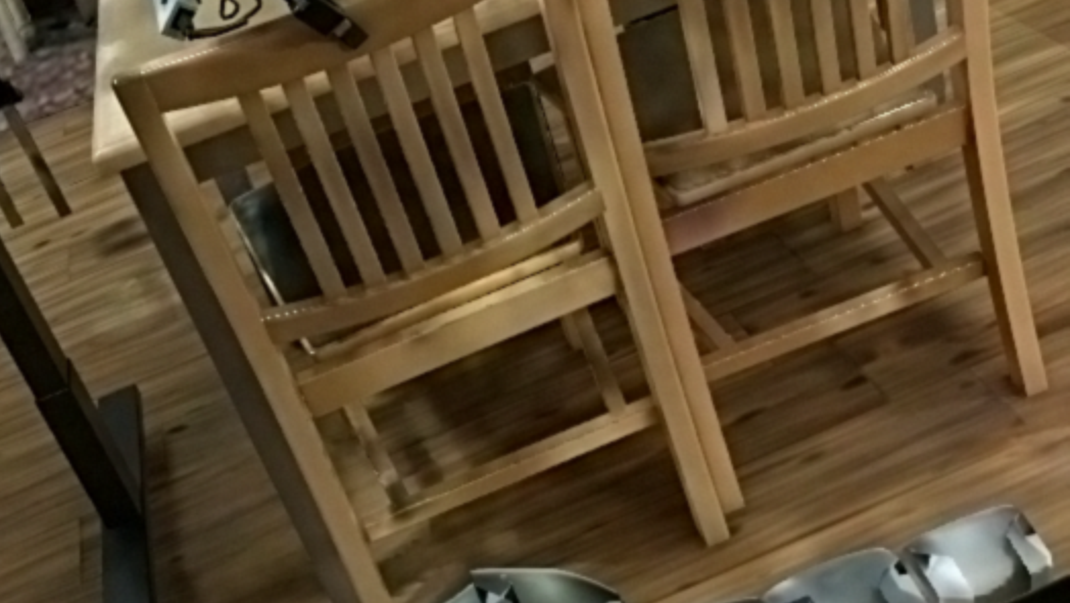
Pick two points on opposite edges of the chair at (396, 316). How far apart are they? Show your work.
True size ≈ 46.6 cm
Edges: (253, 371), (634, 227)
Apparent size = sqrt((634 - 253)^2 + (371 - 227)^2) = 407 px
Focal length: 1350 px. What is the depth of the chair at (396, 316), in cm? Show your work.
Depth = focal length * true size / apparent size = 1350 * 46.6 / 407 = 154.6 cm
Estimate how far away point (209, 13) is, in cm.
168.5
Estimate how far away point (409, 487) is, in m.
1.996
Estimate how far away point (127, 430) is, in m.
2.164
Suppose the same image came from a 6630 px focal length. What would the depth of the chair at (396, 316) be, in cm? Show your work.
Depth = focal length * true size / apparent size = 6630 * 46.6 / 407 = 759.1 cm
